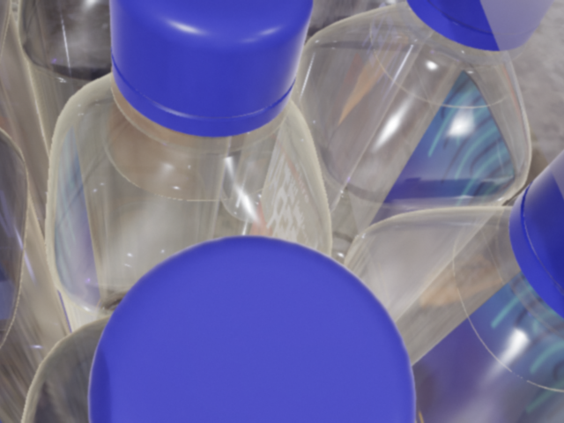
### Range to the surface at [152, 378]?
1.9 in

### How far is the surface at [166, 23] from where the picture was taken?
3.0 in

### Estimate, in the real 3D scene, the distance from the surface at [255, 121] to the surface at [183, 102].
0.5 in

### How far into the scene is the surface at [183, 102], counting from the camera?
3.3 in

